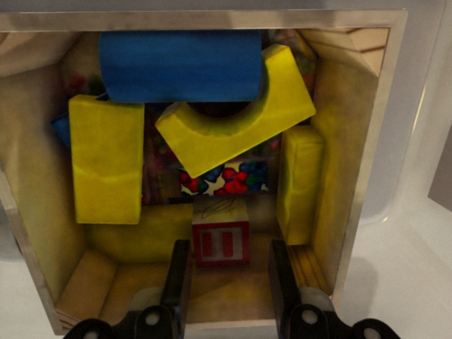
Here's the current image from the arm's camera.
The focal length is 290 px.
(1) Give the along-axis distance from the fingertip plane to the cube.
Solution: 13 millimetres
(2) For alignment with pixel <107, 202>, is a left correction of the hand required? Write 1 for yes and 0 for no.
Solution: 1
(3) What lateral and vertical jog brings the TCP onto the line toward the yellow block at <119, 198>?
Solution: 53 millimetres to the left, then 26 millimetres up
(4) Which is closer to the gripper's fingertips, pixel <285, 85> or pixel <153, 262>?
Solution: pixel <153, 262>
(5) How far laterally do the gripper fingers have to travel to be aligned with the cube?
Solution: 6 millimetres to the left
(6) How far forward must the end effector still travel before its fingertips draw level with the yellow block at <119, 198>?
Solution: 8 millimetres
(7) What up/down adjustment of the end effector, in its own frame, centers it on the cube?
Solution: 4 millimetres up
